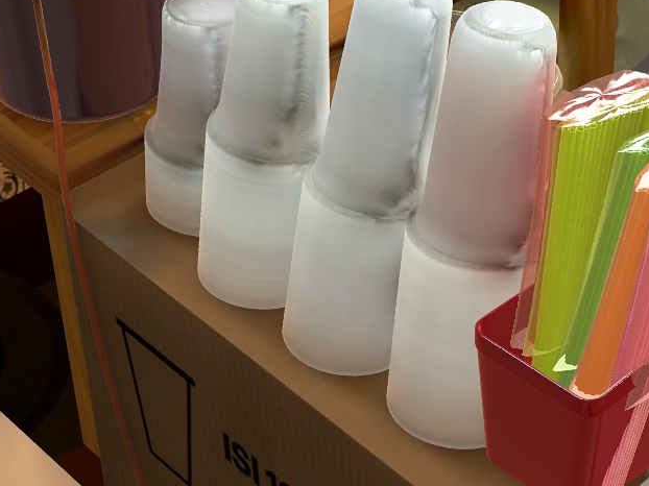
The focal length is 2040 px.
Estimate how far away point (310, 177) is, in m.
1.32
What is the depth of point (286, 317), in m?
1.37
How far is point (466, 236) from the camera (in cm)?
122.1
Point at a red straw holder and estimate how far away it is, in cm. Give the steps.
Location: (560, 441)
Edges: (478, 357), (613, 457)
Span in the image = √((613 − 478)² + (457 − 357)²) = 168 px
Physical span ≈ 10.0 cm
Distance from the camera = focal length × physical span ÷ span in the image = 2040 × 10.0 ÷ 168 = 121.4 cm
